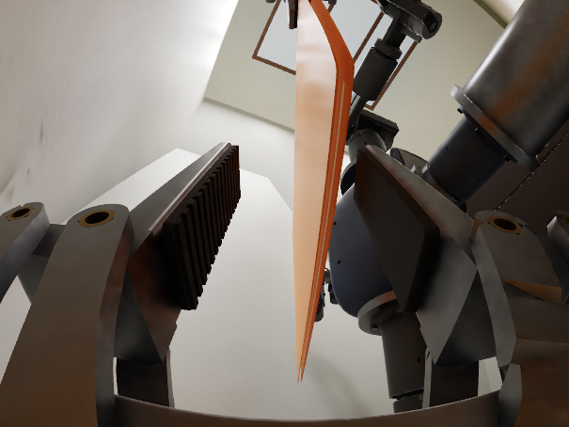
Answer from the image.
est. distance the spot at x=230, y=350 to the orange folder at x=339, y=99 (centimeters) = 62.3
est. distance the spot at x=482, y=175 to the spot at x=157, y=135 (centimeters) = 191.3
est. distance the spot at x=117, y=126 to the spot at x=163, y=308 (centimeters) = 120.6
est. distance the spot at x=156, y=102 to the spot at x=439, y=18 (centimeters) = 144.7
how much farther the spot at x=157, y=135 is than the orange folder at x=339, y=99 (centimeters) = 175.8
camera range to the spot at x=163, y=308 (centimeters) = 4.9
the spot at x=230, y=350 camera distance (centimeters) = 59.8
